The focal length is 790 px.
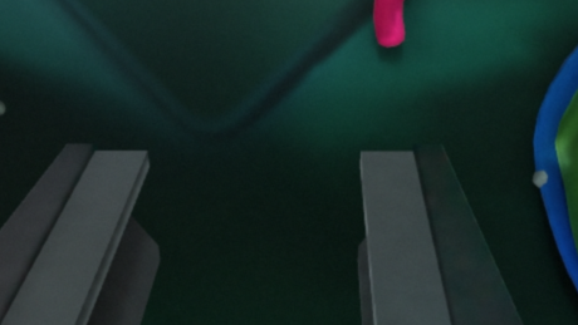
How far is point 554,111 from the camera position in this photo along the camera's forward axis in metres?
0.203

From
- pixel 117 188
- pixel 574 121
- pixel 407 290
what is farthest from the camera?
pixel 574 121

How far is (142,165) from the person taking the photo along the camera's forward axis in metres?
0.112

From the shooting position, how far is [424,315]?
0.081 m

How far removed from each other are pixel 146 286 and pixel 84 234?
21 millimetres

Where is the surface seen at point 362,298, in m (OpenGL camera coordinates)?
(0.010, -0.019, -0.110)

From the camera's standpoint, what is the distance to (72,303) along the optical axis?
85 mm

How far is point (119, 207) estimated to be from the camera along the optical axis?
10.1 cm

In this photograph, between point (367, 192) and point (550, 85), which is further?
point (550, 85)

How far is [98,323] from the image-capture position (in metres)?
0.100

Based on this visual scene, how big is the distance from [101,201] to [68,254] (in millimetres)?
12

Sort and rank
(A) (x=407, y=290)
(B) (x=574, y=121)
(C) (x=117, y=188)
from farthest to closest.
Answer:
(B) (x=574, y=121) → (C) (x=117, y=188) → (A) (x=407, y=290)

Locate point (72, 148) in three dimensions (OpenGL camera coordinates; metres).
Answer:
(-0.031, 0.002, -0.114)

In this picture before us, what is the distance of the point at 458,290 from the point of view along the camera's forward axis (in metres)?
0.083

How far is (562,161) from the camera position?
19.9 centimetres

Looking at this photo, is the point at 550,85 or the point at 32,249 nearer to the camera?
the point at 32,249

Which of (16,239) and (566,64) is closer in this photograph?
(16,239)

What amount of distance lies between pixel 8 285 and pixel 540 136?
153 mm

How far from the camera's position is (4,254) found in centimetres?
9.1

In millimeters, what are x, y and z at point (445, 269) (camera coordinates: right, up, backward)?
(17, -12, -87)

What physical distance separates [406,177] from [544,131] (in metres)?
0.110

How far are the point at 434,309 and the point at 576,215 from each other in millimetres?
127
